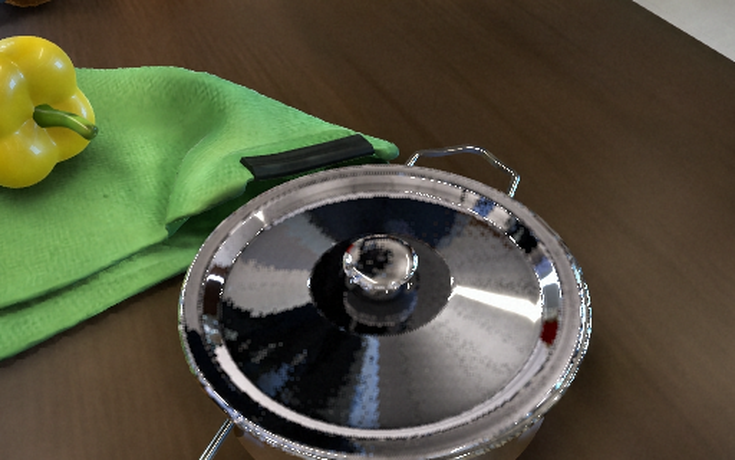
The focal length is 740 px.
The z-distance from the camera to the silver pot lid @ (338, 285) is 18.0cm.
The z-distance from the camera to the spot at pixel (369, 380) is 16.1cm.
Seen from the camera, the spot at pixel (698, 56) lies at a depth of 32.6cm.
